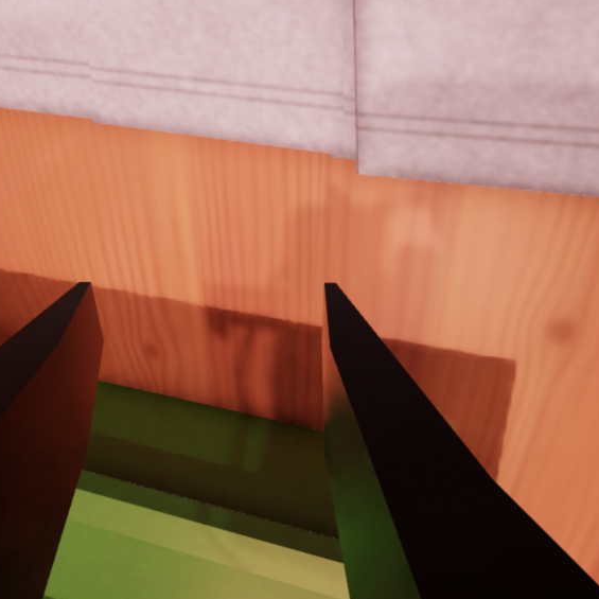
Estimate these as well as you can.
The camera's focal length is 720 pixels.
Tell me how much more distant point <292, 574> is than point <65, 465>. No need to be exact. Write numbers in words.
sixteen centimetres

Estimate depth: point <367, 216>. No need to be exact. Write numbers in words.
twenty-two centimetres

When you look at this picture and think about how far things are from the camera, which would you say is nearer, point <379, 509> or point <180, 370>?
point <379, 509>

Range to point <369, 470>? No need to be exact. Write numbers in words.
six centimetres

